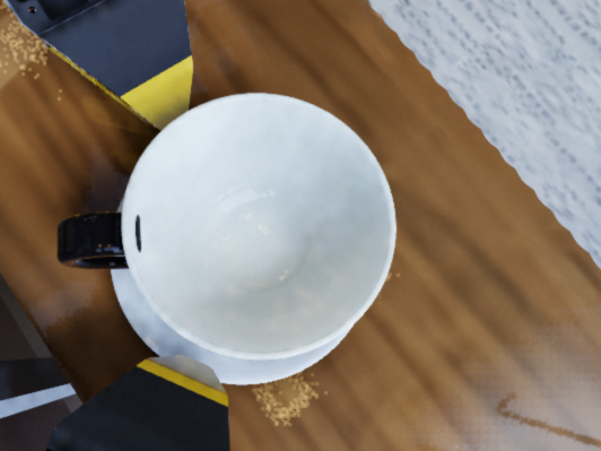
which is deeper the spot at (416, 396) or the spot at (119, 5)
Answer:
The spot at (416, 396)
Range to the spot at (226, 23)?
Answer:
27.8 centimetres
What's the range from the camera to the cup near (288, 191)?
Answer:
23.8 centimetres
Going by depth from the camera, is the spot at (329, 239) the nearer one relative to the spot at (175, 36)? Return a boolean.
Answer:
False
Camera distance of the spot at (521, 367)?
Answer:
25.7 centimetres
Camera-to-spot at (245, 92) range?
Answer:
27.0 centimetres
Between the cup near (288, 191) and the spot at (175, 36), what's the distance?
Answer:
8.7 centimetres
